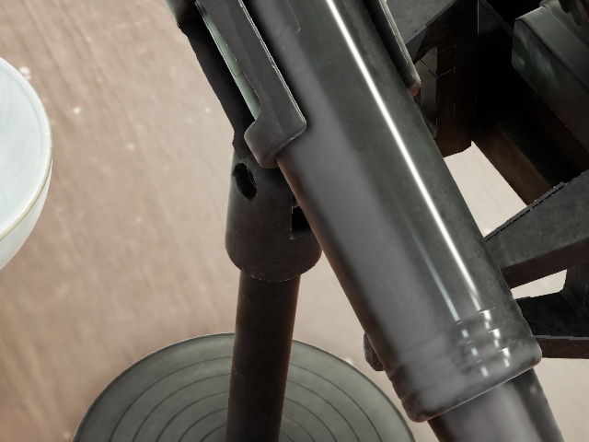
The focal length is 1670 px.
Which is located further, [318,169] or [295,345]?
[295,345]

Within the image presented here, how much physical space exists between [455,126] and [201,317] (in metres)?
0.137

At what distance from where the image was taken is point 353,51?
354 millimetres

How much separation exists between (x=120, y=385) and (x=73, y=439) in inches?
0.94

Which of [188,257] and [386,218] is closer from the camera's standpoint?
[386,218]

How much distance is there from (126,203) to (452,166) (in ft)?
0.403

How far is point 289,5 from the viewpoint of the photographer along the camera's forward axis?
35.3cm

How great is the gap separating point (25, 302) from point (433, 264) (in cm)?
25.3

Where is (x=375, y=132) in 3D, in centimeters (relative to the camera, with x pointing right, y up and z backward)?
(1.7, 1.9, -35.0)

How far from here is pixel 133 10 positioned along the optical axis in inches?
26.12

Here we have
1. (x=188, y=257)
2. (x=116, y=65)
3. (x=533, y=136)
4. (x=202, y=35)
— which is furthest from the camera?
(x=116, y=65)

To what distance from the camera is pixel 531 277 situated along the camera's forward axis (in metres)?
0.401

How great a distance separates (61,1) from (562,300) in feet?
0.985

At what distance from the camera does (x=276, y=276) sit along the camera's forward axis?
416 millimetres

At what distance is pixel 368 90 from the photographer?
1.155 feet

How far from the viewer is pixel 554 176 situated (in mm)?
454

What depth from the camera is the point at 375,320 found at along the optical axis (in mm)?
352

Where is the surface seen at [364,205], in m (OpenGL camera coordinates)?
(0.015, 0.003, -0.348)

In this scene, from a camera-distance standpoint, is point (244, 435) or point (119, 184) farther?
point (119, 184)

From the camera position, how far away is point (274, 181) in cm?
39.2

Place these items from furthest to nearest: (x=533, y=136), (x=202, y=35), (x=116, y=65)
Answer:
(x=116, y=65), (x=533, y=136), (x=202, y=35)

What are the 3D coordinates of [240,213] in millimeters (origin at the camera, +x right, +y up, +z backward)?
(-13, 2, -405)
